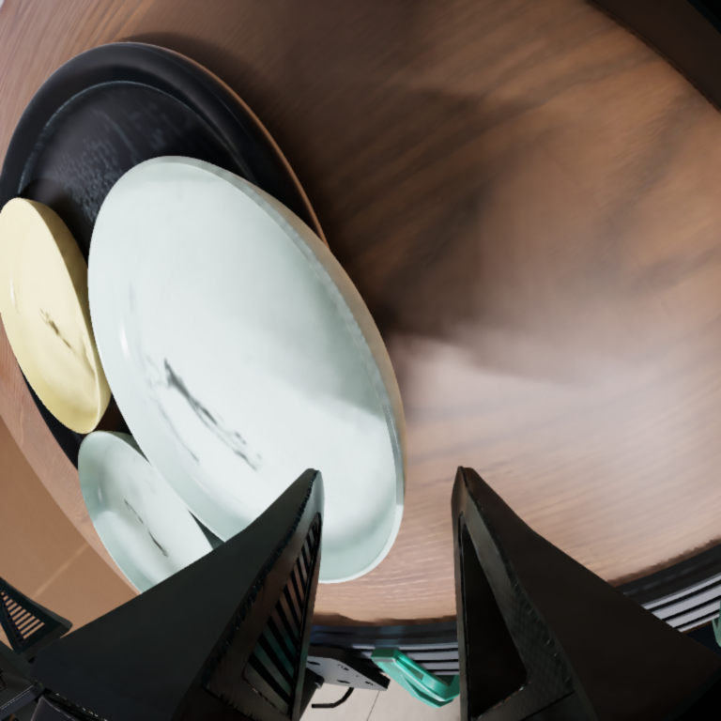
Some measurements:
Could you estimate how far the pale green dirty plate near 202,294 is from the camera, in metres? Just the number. 0.130
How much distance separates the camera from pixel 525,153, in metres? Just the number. 0.090
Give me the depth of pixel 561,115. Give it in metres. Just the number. 0.081
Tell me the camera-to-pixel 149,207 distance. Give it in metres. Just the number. 0.126
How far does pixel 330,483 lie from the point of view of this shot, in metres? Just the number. 0.134
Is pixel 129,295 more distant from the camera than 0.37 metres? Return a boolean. false
